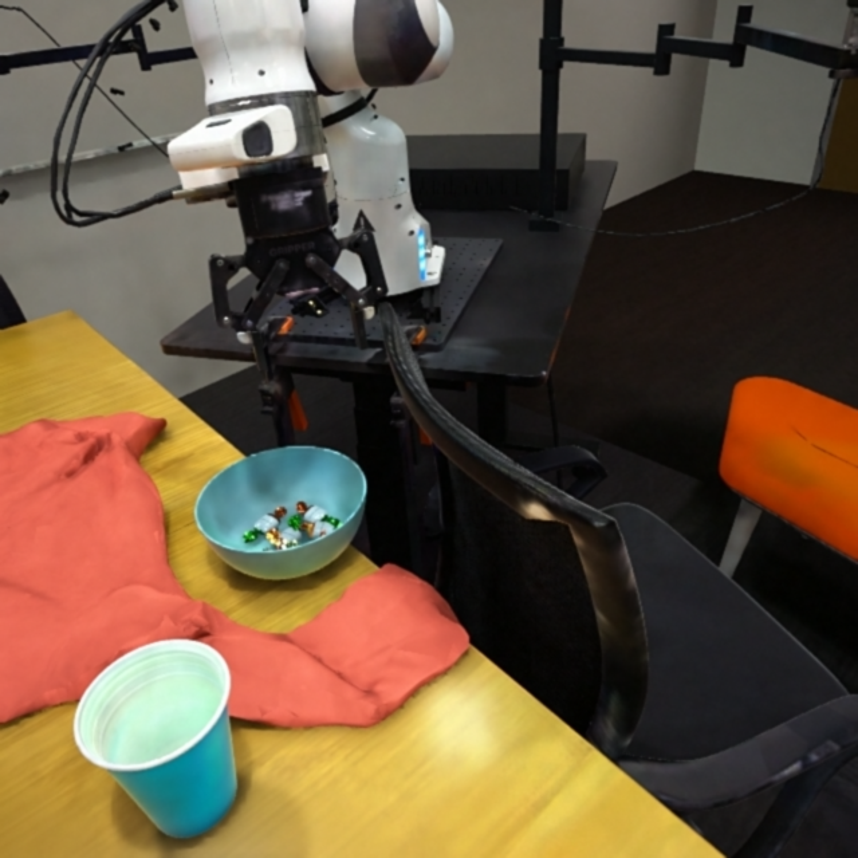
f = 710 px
Is it the orange seat or the light blue bowl that's farther from the camera?
orange seat
How long is the teal cup, as best you can tell in mm? Just the number.
129
